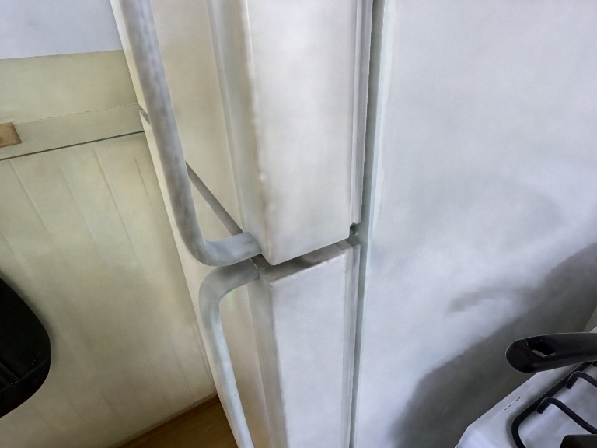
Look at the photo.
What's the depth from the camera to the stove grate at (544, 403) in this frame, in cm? 37.9 cm
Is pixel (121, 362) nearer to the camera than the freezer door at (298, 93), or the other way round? The freezer door at (298, 93)
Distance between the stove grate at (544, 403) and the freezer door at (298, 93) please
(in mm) 421 mm
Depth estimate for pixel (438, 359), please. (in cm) 46.0 cm
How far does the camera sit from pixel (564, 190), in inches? 16.6 in
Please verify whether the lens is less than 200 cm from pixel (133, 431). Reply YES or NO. YES
